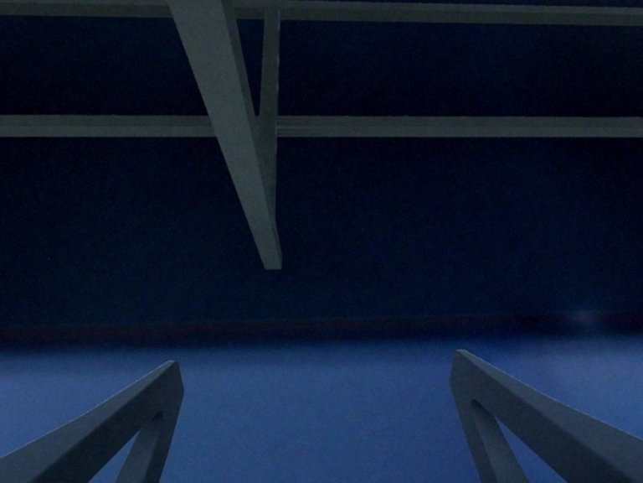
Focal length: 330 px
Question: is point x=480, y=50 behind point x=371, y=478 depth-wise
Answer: yes

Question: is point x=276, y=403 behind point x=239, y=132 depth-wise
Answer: yes

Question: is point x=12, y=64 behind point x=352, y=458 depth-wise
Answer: yes

